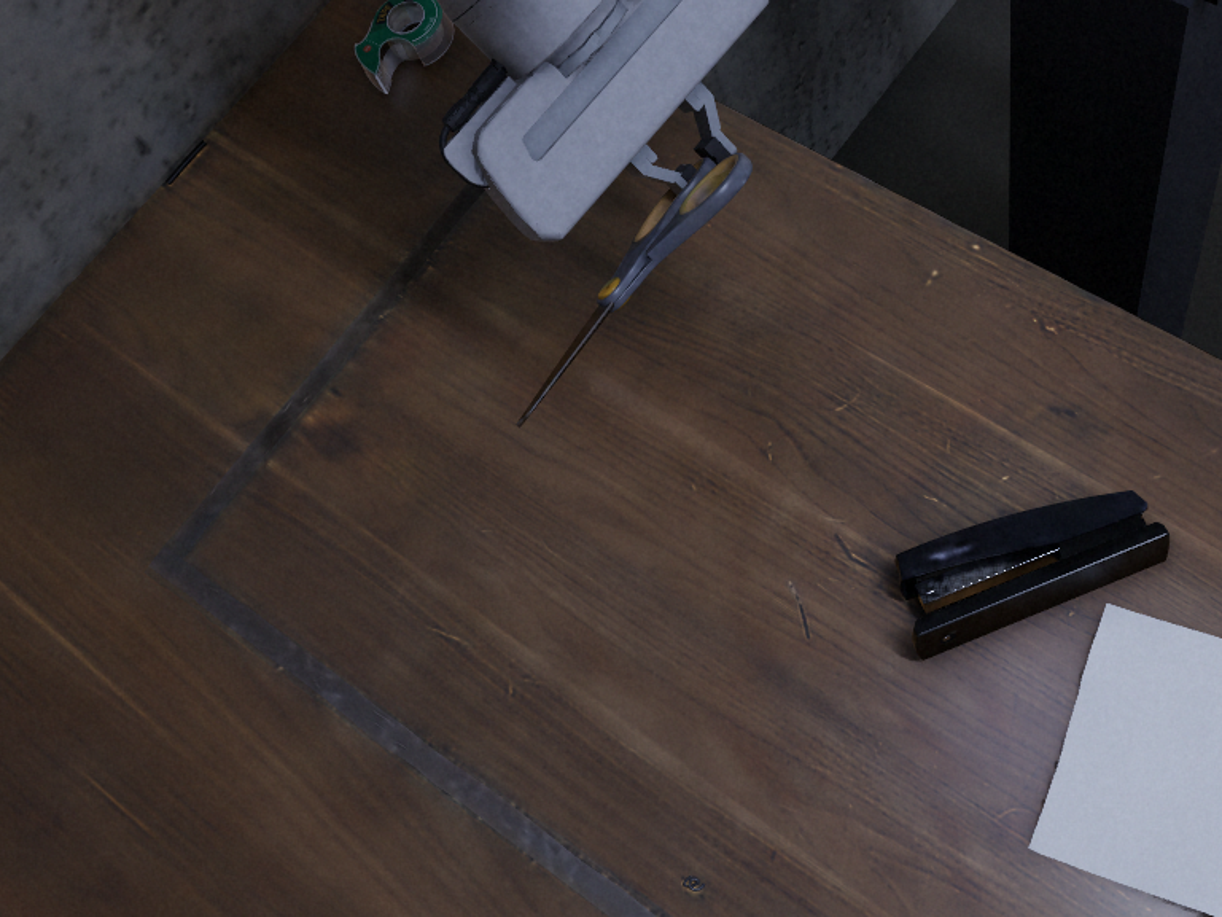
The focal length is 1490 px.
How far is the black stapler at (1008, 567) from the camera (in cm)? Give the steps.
True span: about 13.6 cm
Opposite edges: (921, 602), (1142, 514)
Span in the image = sqrt((1142 - 921)^2 + (602 - 514)^2) = 238 px
Distance = focal length * true span / span in the image = 1490 * 13.6 / 238 = 85.1 cm
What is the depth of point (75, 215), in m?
1.077
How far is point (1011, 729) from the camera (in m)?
0.850
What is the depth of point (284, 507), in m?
0.997
